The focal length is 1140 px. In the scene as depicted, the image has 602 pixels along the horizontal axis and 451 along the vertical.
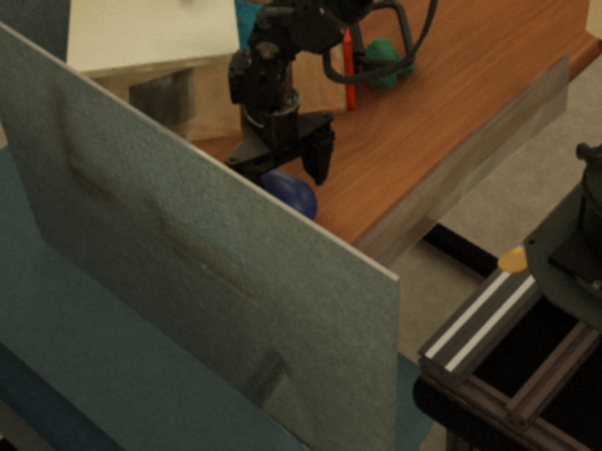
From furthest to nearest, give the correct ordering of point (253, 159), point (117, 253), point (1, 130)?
1. point (1, 130)
2. point (117, 253)
3. point (253, 159)

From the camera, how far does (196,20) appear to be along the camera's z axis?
1.045 m

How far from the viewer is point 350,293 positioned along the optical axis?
0.852 metres

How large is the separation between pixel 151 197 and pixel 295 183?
12.8cm

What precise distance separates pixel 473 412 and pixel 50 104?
0.468 meters

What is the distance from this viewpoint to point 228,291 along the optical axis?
1.001 meters

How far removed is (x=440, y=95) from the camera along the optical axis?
1.107m

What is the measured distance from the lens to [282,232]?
2.866ft

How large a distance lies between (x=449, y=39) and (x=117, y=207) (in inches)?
14.86

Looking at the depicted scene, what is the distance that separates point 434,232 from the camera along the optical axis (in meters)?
1.852

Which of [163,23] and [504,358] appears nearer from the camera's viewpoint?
[504,358]

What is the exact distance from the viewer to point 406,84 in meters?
1.122

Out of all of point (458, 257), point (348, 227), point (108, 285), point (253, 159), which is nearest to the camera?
point (253, 159)

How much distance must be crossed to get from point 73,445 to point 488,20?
604 millimetres

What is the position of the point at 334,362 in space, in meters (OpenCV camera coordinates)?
(0.027, 0.112, 0.930)

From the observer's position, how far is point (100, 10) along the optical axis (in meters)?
1.065

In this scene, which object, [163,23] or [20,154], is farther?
[20,154]

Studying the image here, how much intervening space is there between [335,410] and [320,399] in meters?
0.018

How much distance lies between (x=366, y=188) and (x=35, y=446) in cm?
37.2

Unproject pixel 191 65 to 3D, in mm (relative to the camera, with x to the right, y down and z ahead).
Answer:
(-97, -142, 1016)

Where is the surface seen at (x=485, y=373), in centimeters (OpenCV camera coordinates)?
(15.2, 12.2, 93.9)

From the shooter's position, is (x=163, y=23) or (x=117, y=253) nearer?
(x=163, y=23)

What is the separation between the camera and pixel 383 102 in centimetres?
110.7
